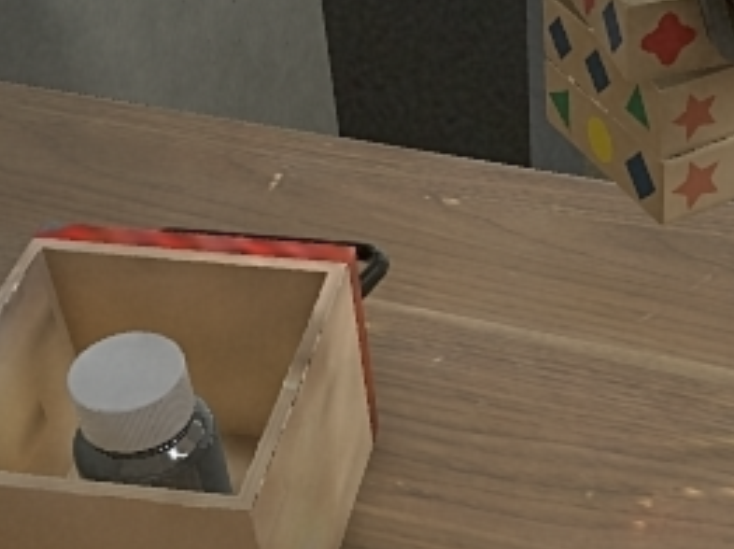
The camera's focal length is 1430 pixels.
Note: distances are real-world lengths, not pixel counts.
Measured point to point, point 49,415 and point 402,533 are 13.2 cm apart.
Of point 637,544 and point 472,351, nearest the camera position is point 637,544.
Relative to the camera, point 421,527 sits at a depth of 50.9 cm.
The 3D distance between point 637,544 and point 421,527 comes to 7.7 cm.
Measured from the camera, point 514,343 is 57.9 cm away.
